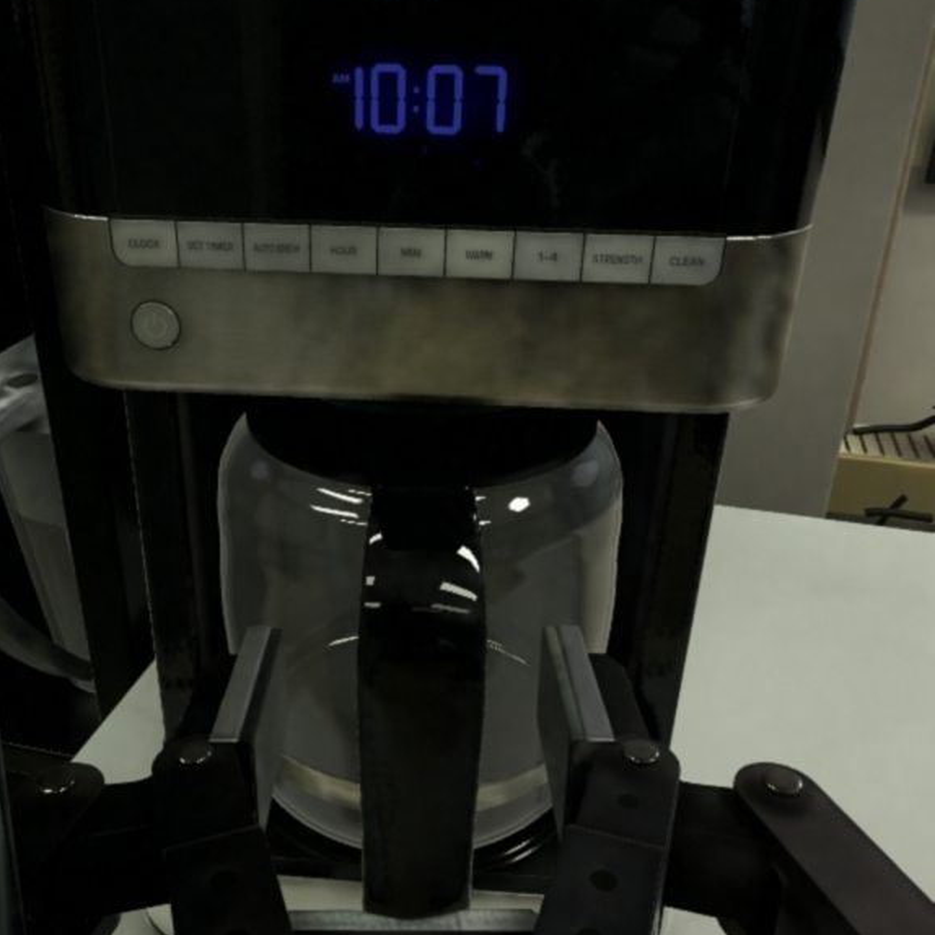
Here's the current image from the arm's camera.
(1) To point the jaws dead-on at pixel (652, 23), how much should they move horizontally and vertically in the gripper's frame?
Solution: Right 51 millimetres, up 121 millimetres
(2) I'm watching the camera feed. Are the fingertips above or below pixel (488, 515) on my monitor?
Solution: Below
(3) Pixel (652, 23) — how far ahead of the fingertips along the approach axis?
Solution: 57 millimetres
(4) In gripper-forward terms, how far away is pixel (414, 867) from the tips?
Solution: 33 millimetres
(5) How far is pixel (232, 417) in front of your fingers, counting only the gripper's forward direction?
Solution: 191 millimetres
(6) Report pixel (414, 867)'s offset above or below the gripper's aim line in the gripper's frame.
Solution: Down 83 millimetres
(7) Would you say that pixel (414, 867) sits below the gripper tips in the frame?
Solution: Yes
